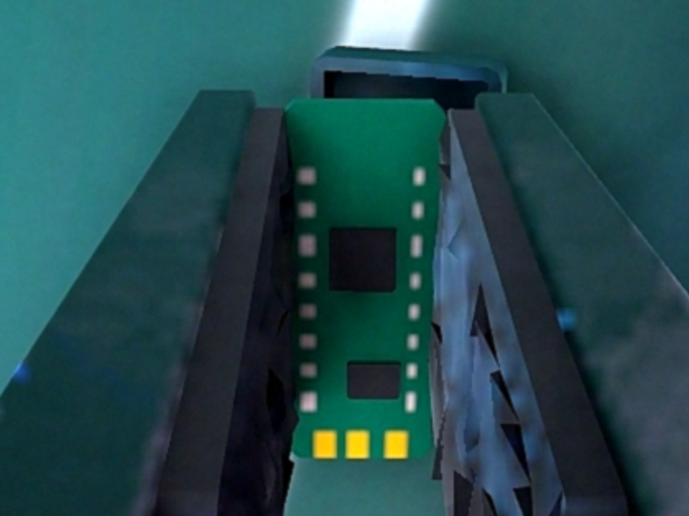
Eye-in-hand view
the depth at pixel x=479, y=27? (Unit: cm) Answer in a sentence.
The distance from the camera to pixel x=479, y=27 is 8.7 centimeters.

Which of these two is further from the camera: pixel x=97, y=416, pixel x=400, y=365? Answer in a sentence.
Of the pair pixel x=97, y=416 and pixel x=400, y=365, the one farther out is pixel x=400, y=365.

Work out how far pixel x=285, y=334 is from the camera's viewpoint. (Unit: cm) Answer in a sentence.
The depth of pixel x=285, y=334 is 6.2 centimeters.

